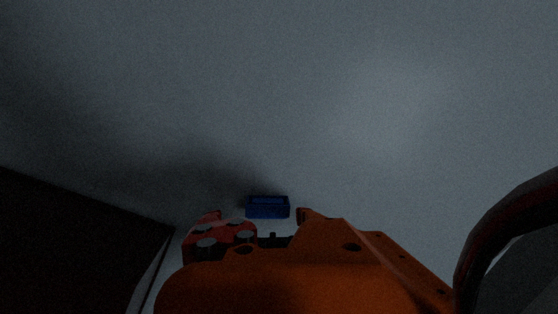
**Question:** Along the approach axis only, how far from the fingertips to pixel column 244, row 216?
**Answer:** ~1.5 cm

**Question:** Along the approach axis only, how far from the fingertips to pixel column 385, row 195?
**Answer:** ~2.0 cm

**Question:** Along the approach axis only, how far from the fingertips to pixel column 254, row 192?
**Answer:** ~1.1 cm

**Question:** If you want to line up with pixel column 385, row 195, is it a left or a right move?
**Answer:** right

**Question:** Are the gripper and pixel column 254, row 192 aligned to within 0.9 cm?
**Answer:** no

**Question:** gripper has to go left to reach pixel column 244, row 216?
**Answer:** yes

